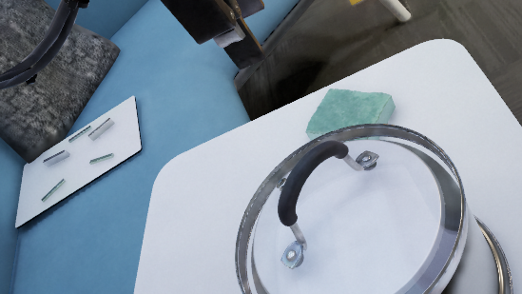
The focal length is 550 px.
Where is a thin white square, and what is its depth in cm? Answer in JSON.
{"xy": [35, 192], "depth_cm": 113.6}
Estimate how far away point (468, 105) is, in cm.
51.9
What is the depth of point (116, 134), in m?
1.139
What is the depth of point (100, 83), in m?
1.390
